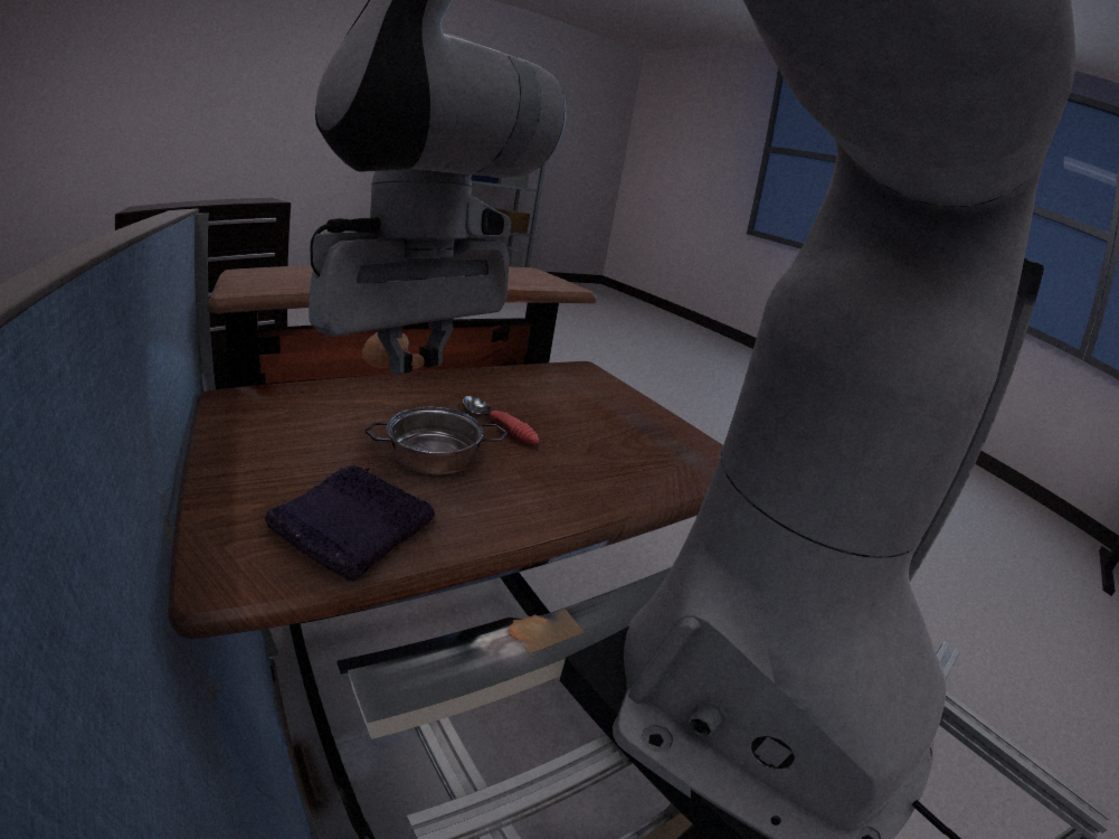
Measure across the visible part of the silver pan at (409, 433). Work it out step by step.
True size: about 13.0 cm
Opposite edges: (373, 440), (501, 440)
Size in pixels = 501 - 373 = 128 px
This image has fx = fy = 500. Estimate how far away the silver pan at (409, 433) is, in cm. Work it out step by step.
Depth = focal length * true size / size in pixels = 500 * 13.0 / 128 = 50.8 cm
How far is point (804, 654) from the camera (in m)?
0.174
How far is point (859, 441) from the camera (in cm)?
15.4
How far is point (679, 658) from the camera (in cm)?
21.2
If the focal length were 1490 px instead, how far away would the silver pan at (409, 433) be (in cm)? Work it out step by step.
Depth = focal length * true size / size in pixels = 1490 * 13.0 / 128 = 151.3 cm
